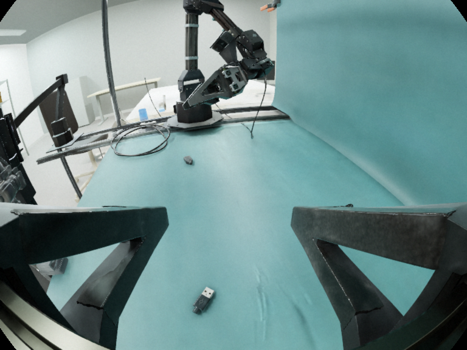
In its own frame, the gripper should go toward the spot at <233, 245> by 0.3 cm to the right and 12.7 cm down.
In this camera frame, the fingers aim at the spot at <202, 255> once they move down.
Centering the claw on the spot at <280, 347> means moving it 5.3 cm to the right and 17.5 cm down.
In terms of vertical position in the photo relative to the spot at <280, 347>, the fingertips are further up.
